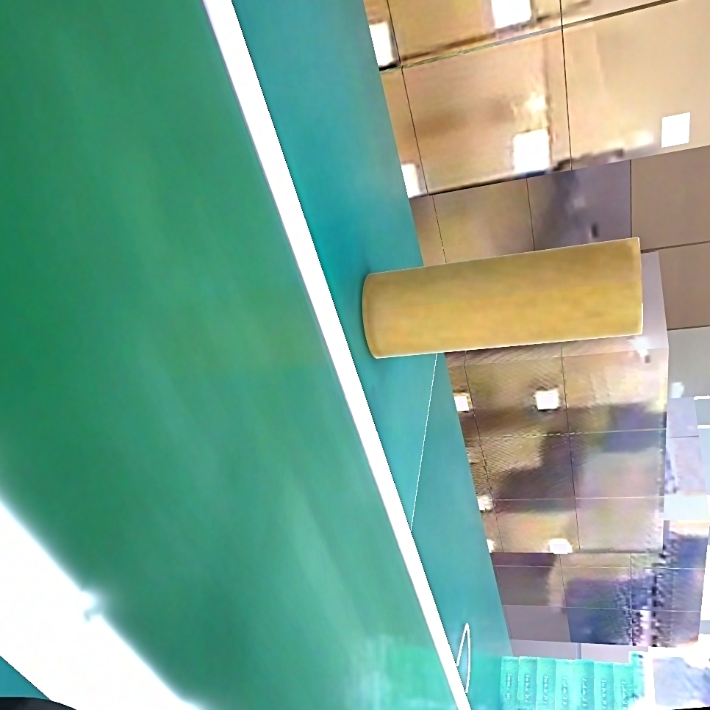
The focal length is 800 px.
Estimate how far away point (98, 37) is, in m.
0.411
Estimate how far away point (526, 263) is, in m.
0.768
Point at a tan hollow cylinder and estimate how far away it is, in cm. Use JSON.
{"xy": [472, 308], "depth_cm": 78.2}
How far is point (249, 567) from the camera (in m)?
0.556
